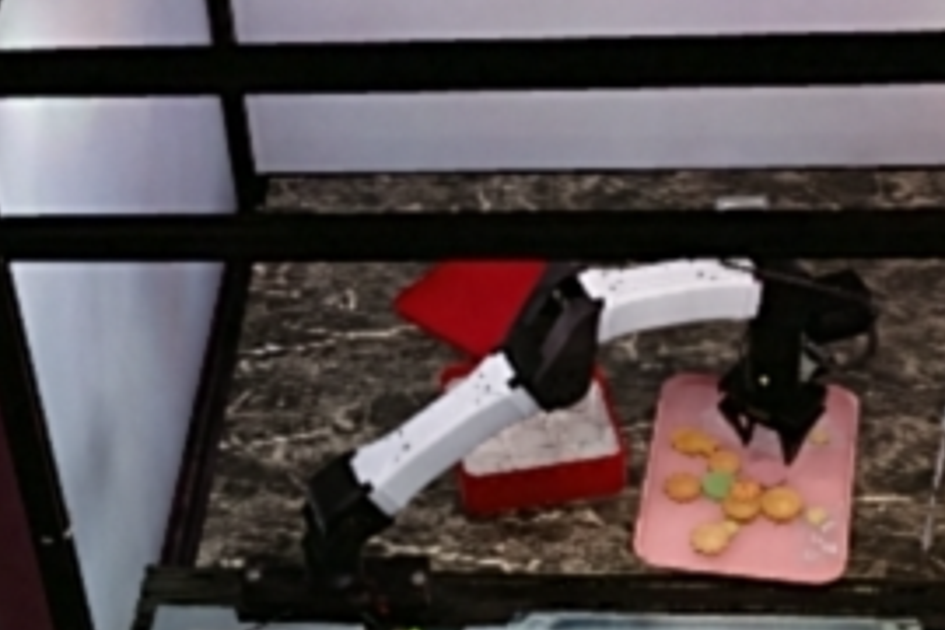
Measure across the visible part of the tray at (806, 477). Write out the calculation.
Actual size ≈ 21.9 cm
Opposite edges: (647, 469), (850, 487)
Size in pixels = √((850 - 647)² + (487 - 469)²) = 204 px
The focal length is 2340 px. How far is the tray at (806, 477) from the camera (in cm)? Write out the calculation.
Distance from the camera = focal length × actual size / size in pixels = 2340 × 21.9 / 204 = 251.2 cm
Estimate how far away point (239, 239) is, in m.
1.87
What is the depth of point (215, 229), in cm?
188.0
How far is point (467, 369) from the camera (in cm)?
270.4
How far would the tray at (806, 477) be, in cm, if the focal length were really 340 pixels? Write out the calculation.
Distance from the camera = focal length × actual size / size in pixels = 340 × 21.9 / 204 = 36.5 cm
